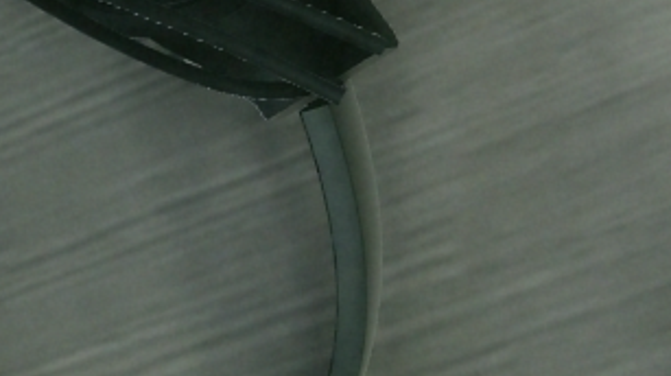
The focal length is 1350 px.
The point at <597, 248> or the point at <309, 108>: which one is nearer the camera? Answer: The point at <309, 108>.
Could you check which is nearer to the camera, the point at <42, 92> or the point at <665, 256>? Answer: The point at <665, 256>.
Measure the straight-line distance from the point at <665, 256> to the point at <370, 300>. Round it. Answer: 5 cm.
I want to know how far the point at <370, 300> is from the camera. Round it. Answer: 18 cm.
